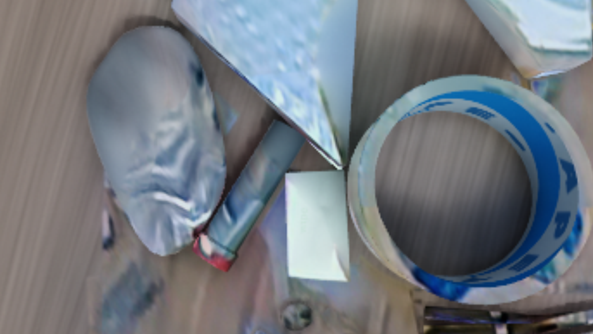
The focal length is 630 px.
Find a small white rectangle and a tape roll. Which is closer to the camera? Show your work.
Small white rectangle: at (322, 229), depth ≈ 29.7 cm
Tape roll: at (517, 279), depth ≈ 24.7 cm
Compare the depths: 24.7 < 29.7
Answer: tape roll
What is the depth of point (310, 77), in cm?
28.8
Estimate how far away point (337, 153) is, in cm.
28.3
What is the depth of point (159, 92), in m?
0.285
